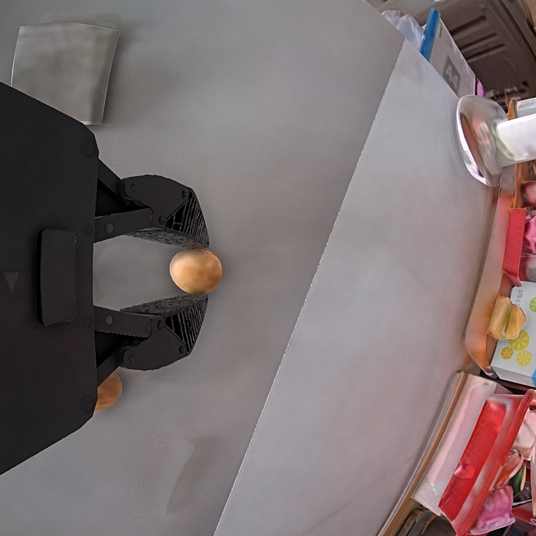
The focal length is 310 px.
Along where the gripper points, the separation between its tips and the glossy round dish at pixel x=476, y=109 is 20 centimeters.
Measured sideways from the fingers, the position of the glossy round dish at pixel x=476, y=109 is 29 centimeters right.
